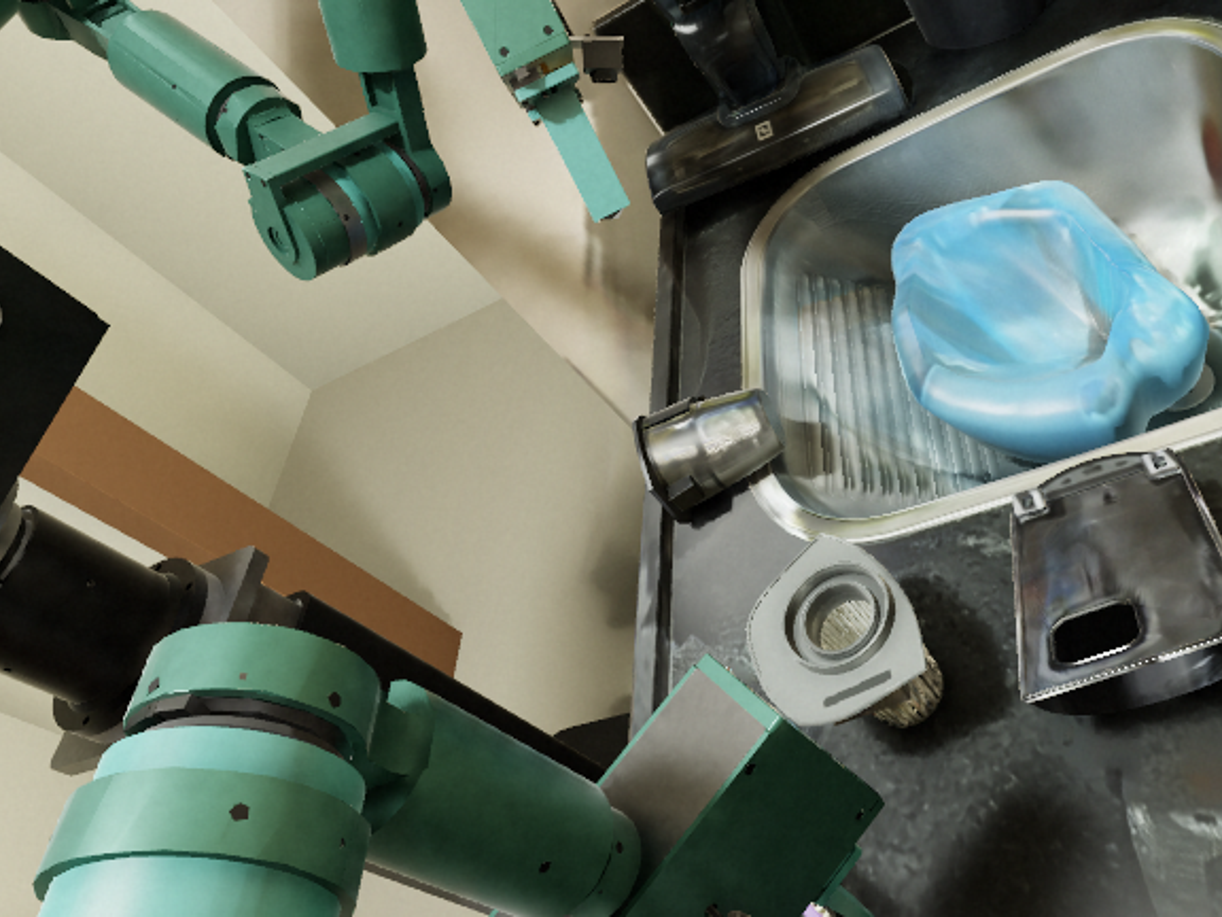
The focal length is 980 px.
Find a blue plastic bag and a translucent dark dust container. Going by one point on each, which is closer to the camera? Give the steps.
Blue plastic bag: pixel (1040, 355), depth ≈ 81.6 cm
Translucent dark dust container: pixel (1148, 550), depth ≈ 46.5 cm
Depths: 46.5 < 81.6
Closer to the camera: translucent dark dust container
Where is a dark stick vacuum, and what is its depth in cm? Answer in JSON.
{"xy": [813, 117], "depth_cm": 91.4}
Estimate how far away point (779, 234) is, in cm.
90.9
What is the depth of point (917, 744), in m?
0.550
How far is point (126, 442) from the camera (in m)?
1.628
